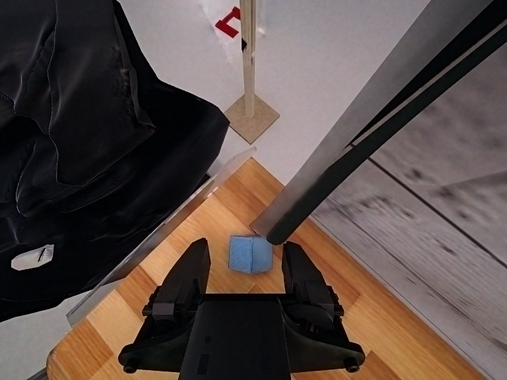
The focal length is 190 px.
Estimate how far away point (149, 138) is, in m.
0.279
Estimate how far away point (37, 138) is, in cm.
21.3
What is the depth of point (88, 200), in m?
0.241
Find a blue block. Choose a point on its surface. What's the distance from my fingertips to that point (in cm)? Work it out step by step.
Where the fingertips would meet: at (246, 254), depth ≈ 13.8 cm
Blue block: at (256, 248), depth ≈ 15.9 cm
Forward = object depth - fingertip depth = 15.9 - 13.8 = 2.1 cm
Right of the fingertips ≈ 0.7 cm
Down from the fingertips ≈ 0.3 cm
Total distance = sqrt(forward^2 + right^2 + down^2) = sqrt(2.1^2 + 0.7^2 + 0.3^2) = 2.2 cm
